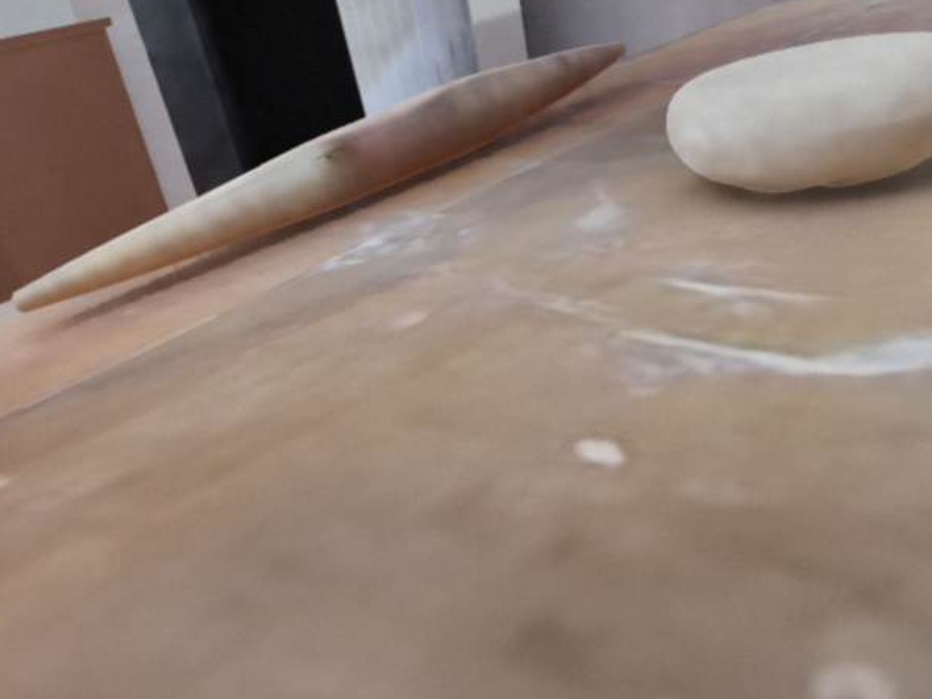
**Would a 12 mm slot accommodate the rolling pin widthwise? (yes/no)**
no

